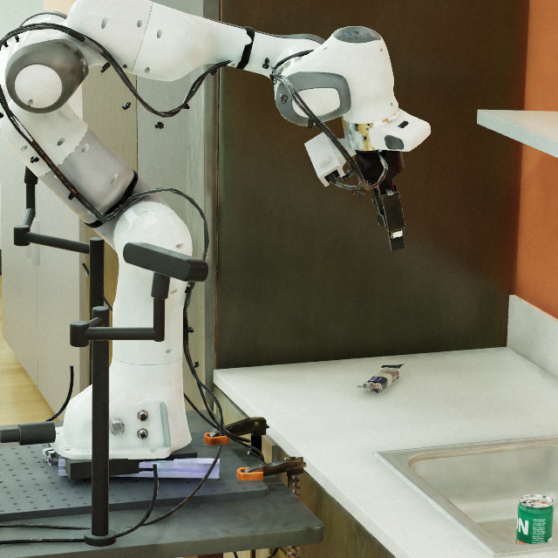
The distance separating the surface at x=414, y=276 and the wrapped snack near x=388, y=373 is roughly 0.24 metres.
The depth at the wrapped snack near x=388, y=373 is 3.89 metres.
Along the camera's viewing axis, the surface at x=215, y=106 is 3.84 metres out.
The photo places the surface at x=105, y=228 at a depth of 3.29 metres.
